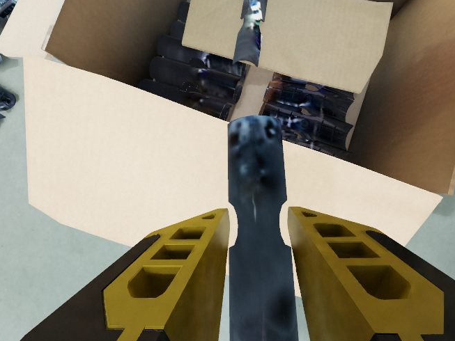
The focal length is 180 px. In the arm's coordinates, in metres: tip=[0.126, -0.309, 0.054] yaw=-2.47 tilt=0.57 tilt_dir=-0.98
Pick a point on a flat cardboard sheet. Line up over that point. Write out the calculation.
Flat cardboard sheet: pixel (327, 40)
Going straight down, the gripper lands at: (254, 202)
Error right in the picture ≈ 0.110 m
Error up in the picture ≈ 0.199 m
Picture right, in the arm's axes = (cos(yaw), sin(yaw)) = (cos(-2.47), sin(-2.47)) = (-0.783, -0.622)
Picture up, in the arm's axes = (-sin(yaw), cos(yaw)) = (0.622, -0.783)
Move = error right × picture right + error up × picture up = 0.110 × (-0.783, -0.622) + 0.199 × (0.622, -0.783) = (0.038, -0.224) m
Goal = tip + move = (0.126, -0.309) + (0.038, -0.224) = (0.164, -0.533) m
Distance to move = √(0.038² + (-0.224)²) = 0.227 m
Lined up to begin with (within 0.02 m)? 0.227 ≥ 0.02, so no
